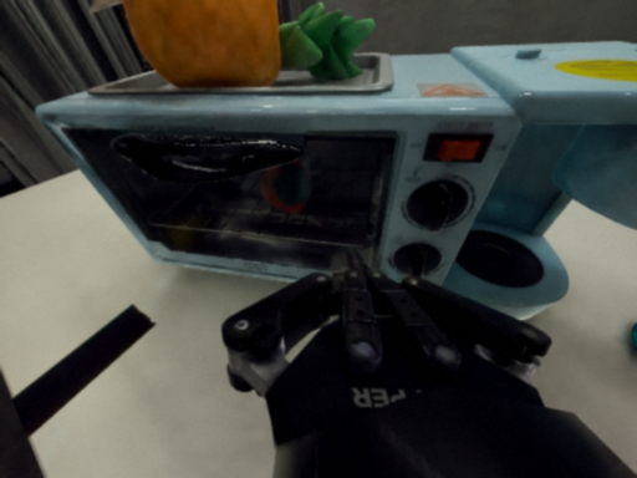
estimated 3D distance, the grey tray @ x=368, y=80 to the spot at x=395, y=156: 4in
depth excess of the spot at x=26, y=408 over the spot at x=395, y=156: 3in
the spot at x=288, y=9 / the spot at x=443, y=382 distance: 55in
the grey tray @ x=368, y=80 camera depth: 8in
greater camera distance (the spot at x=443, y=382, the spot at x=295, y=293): The spot at x=295, y=293
